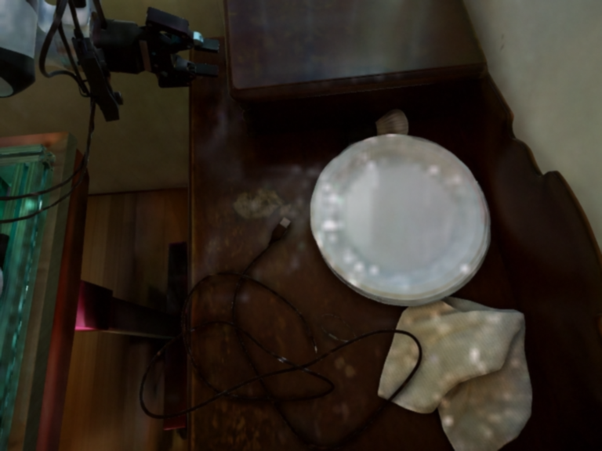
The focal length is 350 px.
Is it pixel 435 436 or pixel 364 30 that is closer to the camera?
pixel 435 436

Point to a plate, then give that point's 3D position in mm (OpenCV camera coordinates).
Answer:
(378, 242), at (112, 25, 514)

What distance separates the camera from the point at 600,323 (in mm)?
368

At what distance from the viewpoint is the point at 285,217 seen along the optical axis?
1.825 ft

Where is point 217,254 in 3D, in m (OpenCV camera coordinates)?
(-0.127, 0.045, 0.537)

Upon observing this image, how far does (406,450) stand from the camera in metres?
0.443

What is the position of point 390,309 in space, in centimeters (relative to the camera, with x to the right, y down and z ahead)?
(12.8, 12.0, 50.3)

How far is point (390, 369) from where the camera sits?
46.7 centimetres

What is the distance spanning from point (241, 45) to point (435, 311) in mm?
472

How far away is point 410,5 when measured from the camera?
544mm

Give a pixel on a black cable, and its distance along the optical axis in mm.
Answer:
(284, 221), 542 mm

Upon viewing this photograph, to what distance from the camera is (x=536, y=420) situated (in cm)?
45.1

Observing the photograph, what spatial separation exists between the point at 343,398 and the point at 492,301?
0.251 metres

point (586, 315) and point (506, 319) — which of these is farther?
point (506, 319)

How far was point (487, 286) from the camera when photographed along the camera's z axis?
0.511m

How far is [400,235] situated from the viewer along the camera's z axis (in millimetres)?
516

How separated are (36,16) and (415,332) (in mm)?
649

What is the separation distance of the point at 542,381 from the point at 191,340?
47.0 cm

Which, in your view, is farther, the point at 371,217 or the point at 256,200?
the point at 256,200

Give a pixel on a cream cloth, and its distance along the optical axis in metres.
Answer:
[485,344], 0.436 metres
